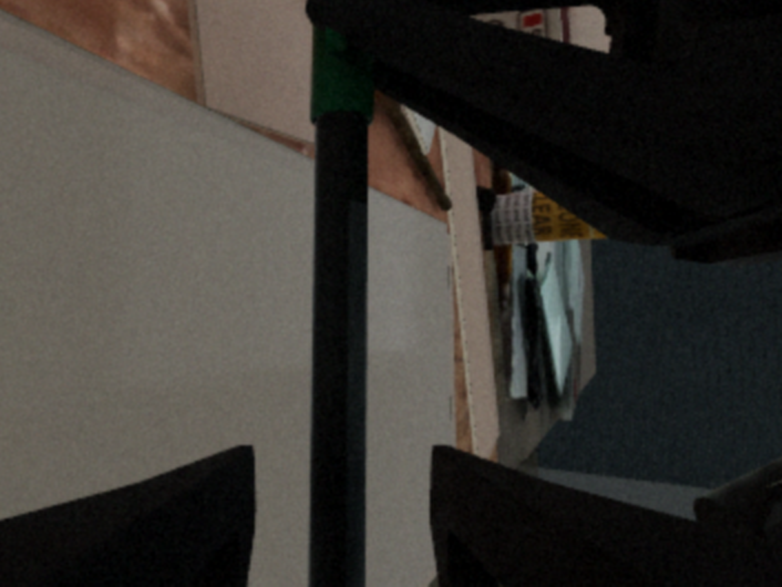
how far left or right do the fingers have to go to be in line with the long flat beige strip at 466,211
right by 10.8 centimetres
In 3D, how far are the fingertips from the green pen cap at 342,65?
about 7.3 centimetres
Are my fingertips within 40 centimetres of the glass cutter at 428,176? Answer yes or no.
yes
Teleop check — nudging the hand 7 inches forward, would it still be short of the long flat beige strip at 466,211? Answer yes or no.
yes
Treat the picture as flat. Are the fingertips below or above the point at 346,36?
below
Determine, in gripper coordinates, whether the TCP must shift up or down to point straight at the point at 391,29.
up
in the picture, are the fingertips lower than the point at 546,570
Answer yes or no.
no
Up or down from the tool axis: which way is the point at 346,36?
up
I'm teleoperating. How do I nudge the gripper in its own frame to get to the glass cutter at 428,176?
right by 6.1 centimetres, up by 4.5 centimetres and forward by 30.8 centimetres
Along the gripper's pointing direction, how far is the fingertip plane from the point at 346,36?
about 1.9 centimetres
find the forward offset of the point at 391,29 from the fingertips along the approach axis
about 1.4 centimetres
